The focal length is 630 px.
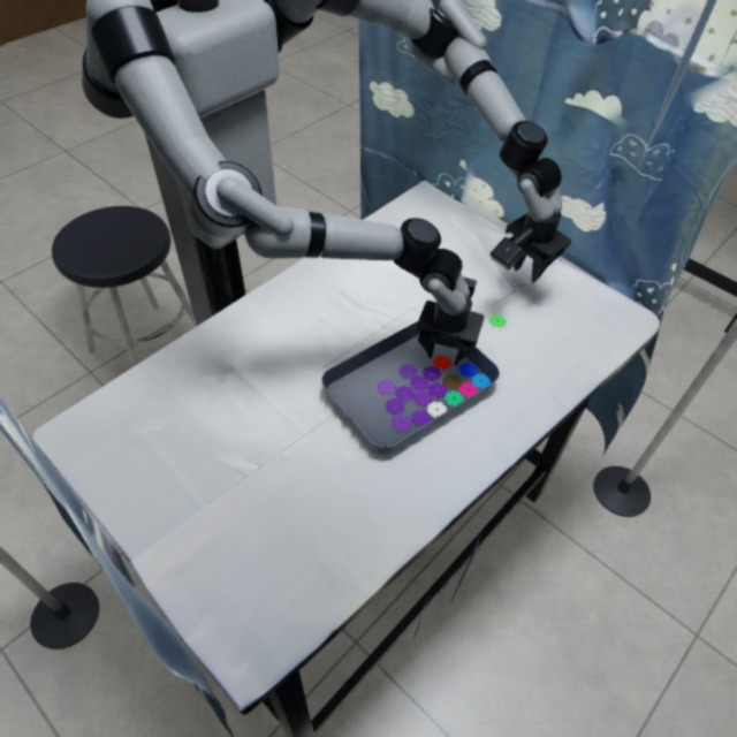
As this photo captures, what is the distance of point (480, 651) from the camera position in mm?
1530

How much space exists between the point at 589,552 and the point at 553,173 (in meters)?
1.086

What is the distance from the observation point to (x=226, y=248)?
140.7 centimetres

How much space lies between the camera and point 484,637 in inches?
61.06

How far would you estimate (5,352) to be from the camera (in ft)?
6.825

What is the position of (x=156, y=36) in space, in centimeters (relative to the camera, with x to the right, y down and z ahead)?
(-26.7, -41.8, 79.2)

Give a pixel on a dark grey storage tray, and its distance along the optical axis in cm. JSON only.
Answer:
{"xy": [366, 413], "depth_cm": 105.4}

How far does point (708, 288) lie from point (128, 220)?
6.718 feet

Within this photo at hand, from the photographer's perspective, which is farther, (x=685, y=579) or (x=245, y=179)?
(x=685, y=579)

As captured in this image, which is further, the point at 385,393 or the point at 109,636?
the point at 109,636

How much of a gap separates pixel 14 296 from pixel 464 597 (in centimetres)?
184.0

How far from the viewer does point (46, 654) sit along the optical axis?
59.07 inches

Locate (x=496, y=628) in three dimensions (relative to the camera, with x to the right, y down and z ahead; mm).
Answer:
(319, 646, 1565)

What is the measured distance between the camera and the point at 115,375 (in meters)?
2.032

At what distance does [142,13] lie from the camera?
784 millimetres

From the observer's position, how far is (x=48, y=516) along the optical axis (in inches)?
67.78

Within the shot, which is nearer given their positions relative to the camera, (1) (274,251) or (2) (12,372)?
(1) (274,251)

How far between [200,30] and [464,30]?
1.507 feet
